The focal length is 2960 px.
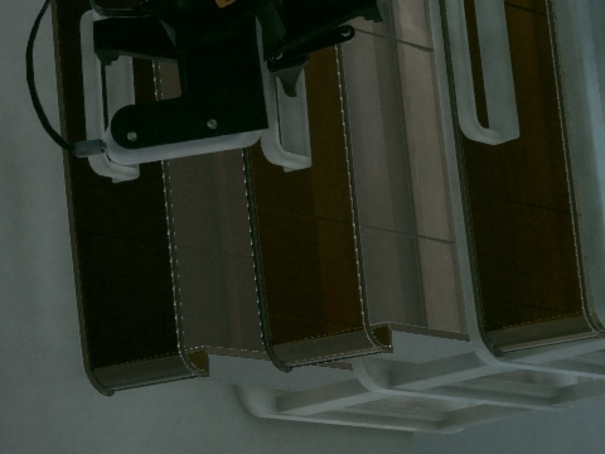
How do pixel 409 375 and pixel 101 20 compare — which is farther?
pixel 409 375

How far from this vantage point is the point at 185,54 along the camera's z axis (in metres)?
1.617

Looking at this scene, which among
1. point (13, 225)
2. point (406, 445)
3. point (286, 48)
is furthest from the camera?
point (406, 445)

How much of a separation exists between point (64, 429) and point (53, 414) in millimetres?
12

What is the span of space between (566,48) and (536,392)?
0.954ft

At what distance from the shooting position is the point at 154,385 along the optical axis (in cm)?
183.3

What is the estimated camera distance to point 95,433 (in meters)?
1.782

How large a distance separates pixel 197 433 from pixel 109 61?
28.4 cm

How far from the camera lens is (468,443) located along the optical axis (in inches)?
85.16

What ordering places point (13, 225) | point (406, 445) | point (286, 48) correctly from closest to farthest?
point (286, 48) → point (13, 225) → point (406, 445)

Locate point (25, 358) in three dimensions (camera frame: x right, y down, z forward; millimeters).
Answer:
(-163, 78, 1749)

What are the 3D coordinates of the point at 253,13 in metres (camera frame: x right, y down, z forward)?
(-0.026, -0.116, 1.604)

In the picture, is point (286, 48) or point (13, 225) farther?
point (13, 225)

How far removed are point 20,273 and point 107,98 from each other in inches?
4.60

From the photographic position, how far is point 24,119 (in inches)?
70.61

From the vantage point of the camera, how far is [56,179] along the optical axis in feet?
5.918

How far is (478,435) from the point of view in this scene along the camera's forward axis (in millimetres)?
2160

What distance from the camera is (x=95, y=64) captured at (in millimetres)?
1744

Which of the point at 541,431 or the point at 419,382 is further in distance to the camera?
the point at 541,431

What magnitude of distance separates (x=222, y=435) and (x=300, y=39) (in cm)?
32.9

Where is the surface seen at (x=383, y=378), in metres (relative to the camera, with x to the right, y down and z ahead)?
(0.051, 0.095, 1.845)

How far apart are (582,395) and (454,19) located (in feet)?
1.066

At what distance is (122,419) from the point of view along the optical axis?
1.804 metres
